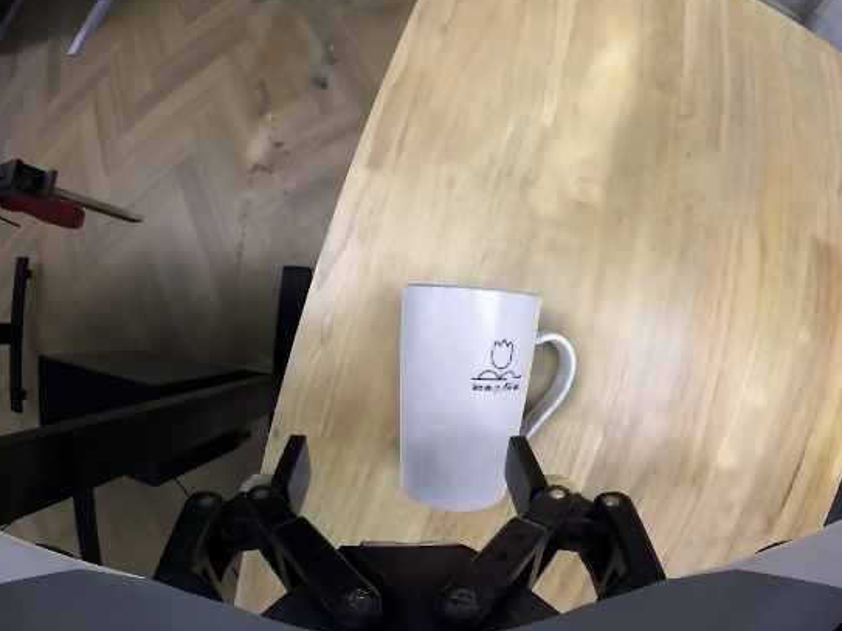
Question: For alignment with the spot at pixel (365, 332), would you move the gripper left or right? Reply in plain English.
Answer: My answer: left.

Question: With a tolerance of 5 cm, is the gripper pointed at the white mug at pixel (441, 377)? Write 1 for yes and 0 for no.
Answer: 1

Question: In gripper coordinates, how is the spot at pixel (11, 442) offset from the fingertips? Reply in plain English.
Answer: 37.4 cm to the left, 8.0 cm down and 6.7 cm forward.

Question: The spot at pixel (340, 496) - right of the hand or not? Write 1 for yes and 0 for no.
Answer: 0

Question: Where along the depth axis is the white mug, counting from the camera? Reply in plain English.
Answer: Somewhere near 22.8 cm.

Question: Estimate how much forward motion is left before the fingertips draw level with the spot at pixel (365, 332). Reply in plain English.
Answer: That'd be 13.1 cm.

Question: Camera distance of the spot at pixel (340, 496)? Reply in plain English.
Answer: About 31.7 cm from the camera.

